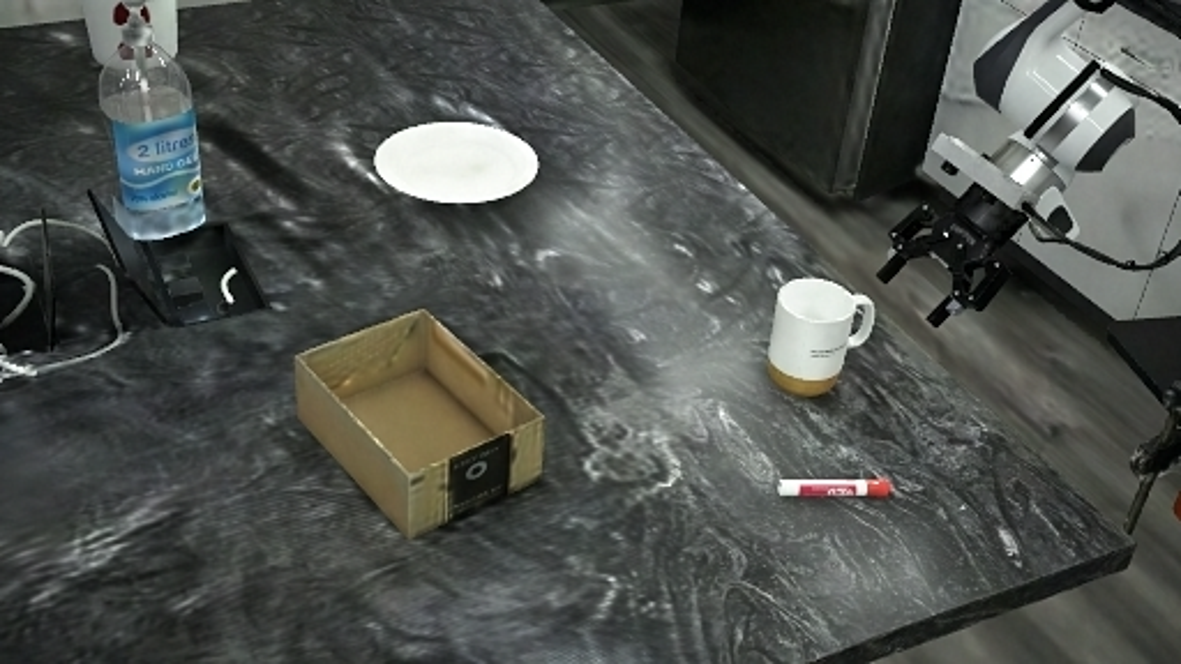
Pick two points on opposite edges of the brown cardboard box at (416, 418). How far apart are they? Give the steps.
Actual span ~ 18.4 cm
Edges: (352, 477), (481, 360)
Apparent span = sqrt((481 - 352)**2 + (477 - 360)**2) = 174 px
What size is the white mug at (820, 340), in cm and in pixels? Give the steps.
Actual span ~ 13.5 cm
Edges: (811, 396), (830, 281)
Apparent span = sqrt((830 - 811)**2 + (396 - 281)**2) = 117 px
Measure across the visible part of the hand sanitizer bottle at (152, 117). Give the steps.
Actual span ~ 10.8 cm
Edges: (104, 125), (193, 112)
Apparent span = sqrt((193 - 104)**2 + (125 - 112)**2) = 90 px
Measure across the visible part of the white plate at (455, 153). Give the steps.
Actual span ~ 23.0 cm
Edges: (373, 162), (537, 162)
Apparent span = 537 - 373 = 164 px
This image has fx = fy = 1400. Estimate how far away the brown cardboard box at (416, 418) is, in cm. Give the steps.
Depth = focal length * actual span / apparent span = 1400 * 18.4 / 174 = 148.0 cm
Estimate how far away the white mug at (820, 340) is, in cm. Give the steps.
Depth = focal length * actual span / apparent span = 1400 * 13.5 / 117 = 161.5 cm
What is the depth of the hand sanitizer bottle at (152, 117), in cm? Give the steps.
Depth = focal length * actual span / apparent span = 1400 * 10.8 / 90 = 168.0 cm
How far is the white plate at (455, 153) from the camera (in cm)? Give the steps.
Depth = focal length * actual span / apparent span = 1400 * 23.0 / 164 = 196.3 cm
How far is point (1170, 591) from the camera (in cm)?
280.8
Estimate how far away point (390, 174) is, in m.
1.94
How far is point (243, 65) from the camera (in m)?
2.22
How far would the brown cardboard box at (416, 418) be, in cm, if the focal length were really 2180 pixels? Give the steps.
Depth = focal length * actual span / apparent span = 2180 * 18.4 / 174 = 230.5 cm
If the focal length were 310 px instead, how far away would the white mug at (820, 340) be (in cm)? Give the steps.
Depth = focal length * actual span / apparent span = 310 * 13.5 / 117 = 35.8 cm
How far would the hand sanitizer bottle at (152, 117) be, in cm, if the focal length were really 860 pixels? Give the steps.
Depth = focal length * actual span / apparent span = 860 * 10.8 / 90 = 103.2 cm
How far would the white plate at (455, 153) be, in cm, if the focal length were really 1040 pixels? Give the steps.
Depth = focal length * actual span / apparent span = 1040 * 23.0 / 164 = 145.9 cm
